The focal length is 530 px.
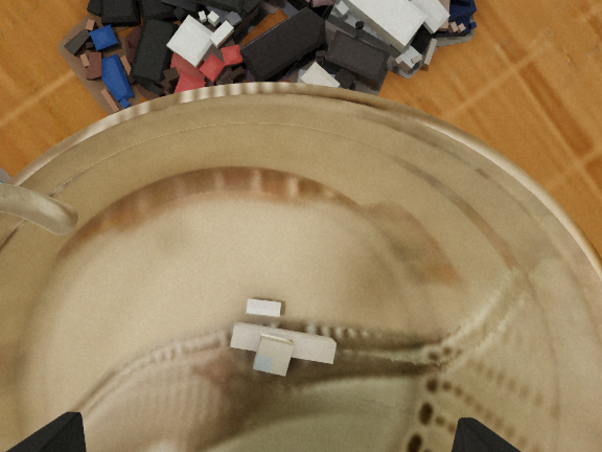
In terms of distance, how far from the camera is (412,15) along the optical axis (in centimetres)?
24.3

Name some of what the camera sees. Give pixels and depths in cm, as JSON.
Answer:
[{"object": "white block", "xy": [270, 312], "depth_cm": 23.9}, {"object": "long white brick", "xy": [326, 345], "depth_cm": 25.1}]

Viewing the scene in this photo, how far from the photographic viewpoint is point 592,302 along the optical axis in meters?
0.153

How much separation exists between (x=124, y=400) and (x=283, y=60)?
0.575 ft

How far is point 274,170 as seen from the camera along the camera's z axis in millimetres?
241

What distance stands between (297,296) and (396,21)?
0.135m

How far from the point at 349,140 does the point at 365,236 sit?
0.089 m

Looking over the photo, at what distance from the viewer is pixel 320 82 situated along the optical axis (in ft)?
0.808

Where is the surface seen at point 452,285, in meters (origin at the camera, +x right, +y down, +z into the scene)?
(0.065, 0.026, 0.234)

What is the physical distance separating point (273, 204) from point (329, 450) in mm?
123

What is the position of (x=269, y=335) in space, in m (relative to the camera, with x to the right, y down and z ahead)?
(-0.015, 0.050, 0.246)

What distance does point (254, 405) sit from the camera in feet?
0.841

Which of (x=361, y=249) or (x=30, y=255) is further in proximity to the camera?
(x=361, y=249)

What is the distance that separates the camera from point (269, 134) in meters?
0.189

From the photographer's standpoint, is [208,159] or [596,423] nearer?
[596,423]

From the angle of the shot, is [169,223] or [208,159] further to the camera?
[169,223]

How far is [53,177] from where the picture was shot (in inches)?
6.63

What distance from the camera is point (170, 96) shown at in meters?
0.148
